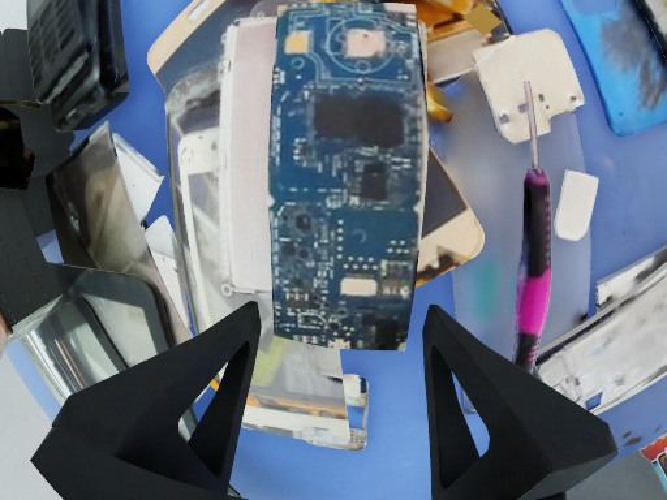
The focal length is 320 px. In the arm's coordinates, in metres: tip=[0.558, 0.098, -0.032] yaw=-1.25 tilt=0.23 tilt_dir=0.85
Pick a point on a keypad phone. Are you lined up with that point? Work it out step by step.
Keypad phone: pixel (57, 37)
Going straight down, the gripper lands at: (343, 312)
Error right in the picture ≈ -0.138 m
Error up in the picture ≈ 0.124 m
Picture right, in the arm's axes = (cos(yaw), sin(yaw)) = (cos(-1.25), sin(-1.25)) = (0.315, -0.949)
Picture up, in the arm's axes = (-sin(yaw), cos(yaw)) = (0.949, 0.315)
Move = error right × picture right + error up × picture up = -0.138 × (0.315, -0.949) + 0.124 × (0.949, 0.315) = (0.074, 0.170) m
Target = tip + move = (0.558, 0.098) + (0.074, 0.170) = (0.632, 0.268) m
Length of the move = √(0.074² + 0.170²) = 0.185 m
Lined up (within 0.02 m)? 0.185 ≥ 0.02, so no
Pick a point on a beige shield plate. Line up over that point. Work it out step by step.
Beige shield plate: pixel (498, 74)
Going straight down, the gripper lands at: (343, 312)
Error right in the picture ≈ 0.053 m
Error up in the picture ≈ 0.094 m
Picture right, in the arm's axes = (cos(yaw), sin(yaw)) = (cos(-1.25), sin(-1.25)) = (0.315, -0.949)
Picture up, in the arm's axes = (-sin(yaw), cos(yaw)) = (0.949, 0.315)
Move = error right × picture right + error up × picture up = 0.053 × (0.315, -0.949) + 0.094 × (0.949, 0.315) = (0.106, -0.021) m
Target = tip + move = (0.558, 0.098) + (0.106, -0.021) = (0.664, 0.077) m
Length of the move = √(0.106² + (-0.021)²) = 0.108 m
Already lined up (within 0.02 m)? 0.108 ≥ 0.02, so no
